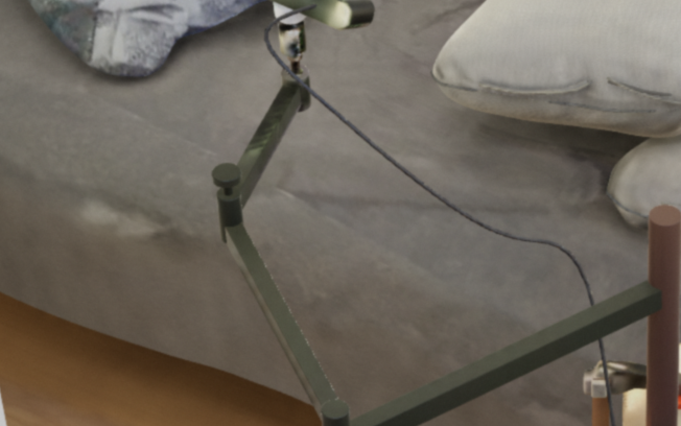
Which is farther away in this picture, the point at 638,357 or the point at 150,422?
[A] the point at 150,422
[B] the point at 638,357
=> [A]
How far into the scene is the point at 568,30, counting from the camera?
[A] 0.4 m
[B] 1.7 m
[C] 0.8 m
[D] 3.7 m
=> [D]
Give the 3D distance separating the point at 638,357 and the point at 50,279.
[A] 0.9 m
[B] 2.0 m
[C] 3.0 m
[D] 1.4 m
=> [A]
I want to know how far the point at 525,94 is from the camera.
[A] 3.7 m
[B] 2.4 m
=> [A]
